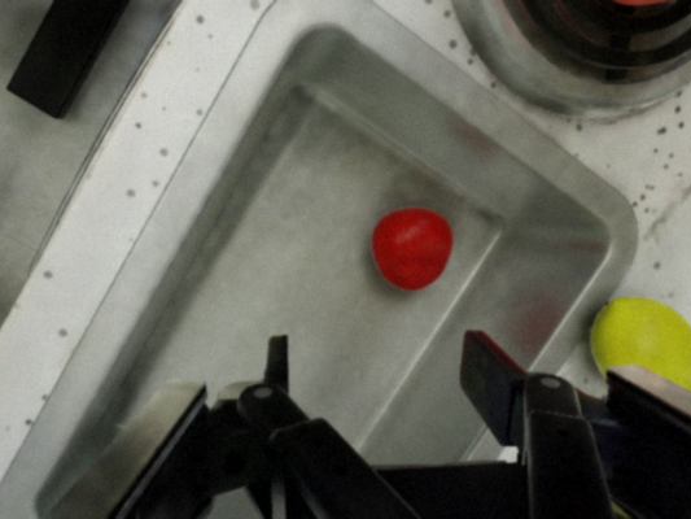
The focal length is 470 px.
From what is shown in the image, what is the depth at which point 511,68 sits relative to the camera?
0.576 ft

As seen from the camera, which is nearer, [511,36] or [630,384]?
[630,384]

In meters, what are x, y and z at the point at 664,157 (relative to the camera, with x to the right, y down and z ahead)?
(0.135, -0.043, 0.209)

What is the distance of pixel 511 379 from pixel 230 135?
0.394 feet

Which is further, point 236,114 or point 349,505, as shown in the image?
point 236,114

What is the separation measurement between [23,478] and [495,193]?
24.1 cm

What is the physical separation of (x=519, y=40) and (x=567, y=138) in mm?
48

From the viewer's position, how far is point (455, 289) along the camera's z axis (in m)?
0.28

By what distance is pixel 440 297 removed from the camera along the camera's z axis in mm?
276

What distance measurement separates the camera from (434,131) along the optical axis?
208 mm

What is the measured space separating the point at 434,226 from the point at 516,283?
55 millimetres

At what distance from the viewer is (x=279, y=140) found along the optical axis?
23.6 centimetres

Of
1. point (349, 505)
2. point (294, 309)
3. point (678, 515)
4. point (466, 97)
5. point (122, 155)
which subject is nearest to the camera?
point (349, 505)

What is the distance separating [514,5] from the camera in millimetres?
172

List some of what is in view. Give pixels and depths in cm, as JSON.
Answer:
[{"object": "red fruit", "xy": [398, 248], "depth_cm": 23.1}]

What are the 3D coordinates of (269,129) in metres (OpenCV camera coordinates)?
(-0.038, -0.064, 0.232)

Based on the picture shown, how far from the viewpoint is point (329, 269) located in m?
0.26

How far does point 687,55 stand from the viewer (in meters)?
0.19
